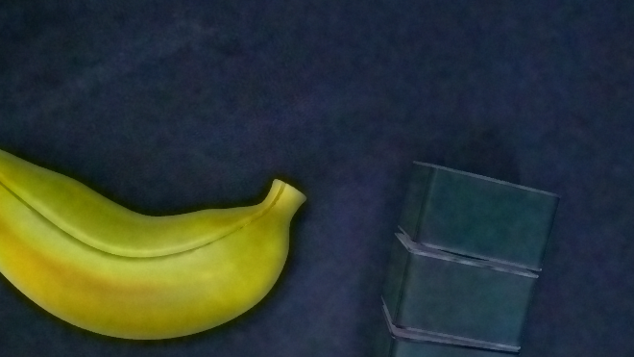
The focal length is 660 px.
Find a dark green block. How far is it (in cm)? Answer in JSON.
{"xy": [450, 221], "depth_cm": 17.5}
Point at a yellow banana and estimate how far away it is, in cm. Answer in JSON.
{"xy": [138, 279], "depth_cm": 17.3}
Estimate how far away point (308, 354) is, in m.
0.216
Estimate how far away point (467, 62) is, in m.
0.207
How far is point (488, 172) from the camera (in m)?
0.213
